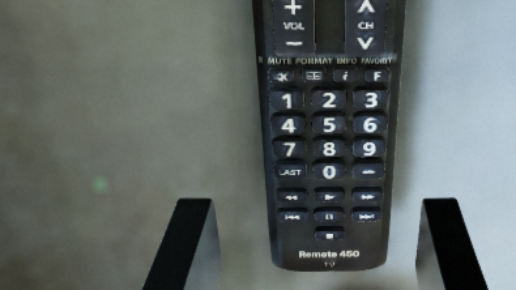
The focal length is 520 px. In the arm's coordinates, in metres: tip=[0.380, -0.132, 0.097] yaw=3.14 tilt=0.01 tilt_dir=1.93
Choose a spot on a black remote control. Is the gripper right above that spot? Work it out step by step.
Black remote control: at (332, 8)
Going straight down, the gripper lands at: (322, 73)
Gap right in the image ≈ 0.003 m
Gap up in the image ≈ 0.023 m
Image right, in the arm's axes = (cos(yaw), sin(yaw)) = (cos(3.14), sin(3.14)) = (-1.000, 0.002)
Image up, in the arm's axes = (-sin(yaw), cos(yaw)) = (-0.002, -1.000)
Move = gap right × image right + gap up × image up = 0.003 × (-1.000, 0.002) + 0.023 × (-0.002, -1.000) = (-0.003, -0.023) m
Target = tip + move = (0.380, -0.132) + (-0.003, -0.023) = (0.377, -0.155) m
Distance to move = √((-0.003)² + (-0.023)²) = 0.023 m
Lined up (within 0.02 m)? 0.023 ≥ 0.02, so no
